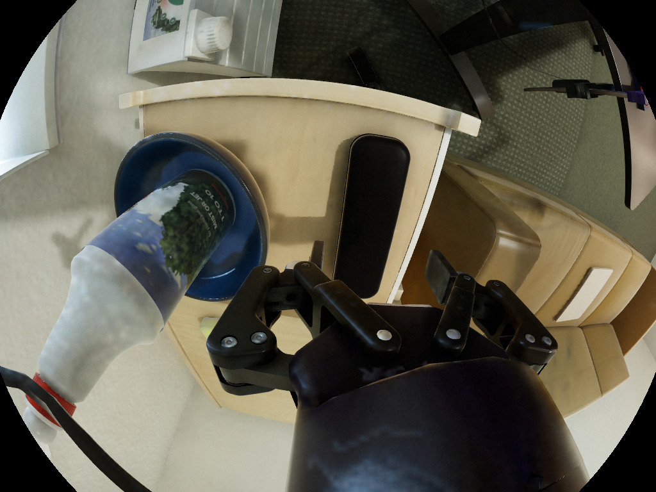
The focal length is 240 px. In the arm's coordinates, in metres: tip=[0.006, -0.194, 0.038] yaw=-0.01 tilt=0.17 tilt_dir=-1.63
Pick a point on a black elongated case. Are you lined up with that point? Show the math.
Black elongated case: pixel (369, 157)
Going straight down, the gripper lands at: (369, 215)
Gap right in the image ≈ -0.007 m
Gap up in the image ≈ 0.054 m
Image right, in the arm's axes = (cos(yaw), sin(yaw)) = (cos(-0.01), sin(-0.01)) = (1.000, -0.010)
Image up, in the arm's axes = (-sin(yaw), cos(yaw)) = (0.010, 1.000)
Move = gap right × image right + gap up × image up = -0.007 × (1.000, -0.010) + 0.054 × (0.010, 1.000) = (-0.006, 0.054) m
Goal = tip + move = (0.006, -0.194) + (-0.006, 0.054) = (0.000, -0.140) m
Length of the move = √((-0.006)² + 0.054²) = 0.054 m
Lined up (within 0.02 m)? 0.054 ≥ 0.02, so no
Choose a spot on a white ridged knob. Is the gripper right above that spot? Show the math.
White ridged knob: pixel (218, 32)
Going straight down, the gripper lands at: (369, 215)
Gap right in the image ≈ -0.215 m
Gap up in the image ≈ 0.214 m
Image right, in the arm's axes = (cos(yaw), sin(yaw)) = (cos(-0.01), sin(-0.01)) = (1.000, -0.010)
Image up, in the arm's axes = (-sin(yaw), cos(yaw)) = (0.010, 1.000)
Move = gap right × image right + gap up × image up = -0.215 × (1.000, -0.010) + 0.214 × (0.010, 1.000) = (-0.213, 0.216) m
Goal = tip + move = (0.006, -0.194) + (-0.213, 0.216) = (-0.207, 0.022) m
Length of the move = √((-0.213)² + 0.216²) = 0.303 m
Lined up (within 0.02 m)? 0.303 ≥ 0.02, so no
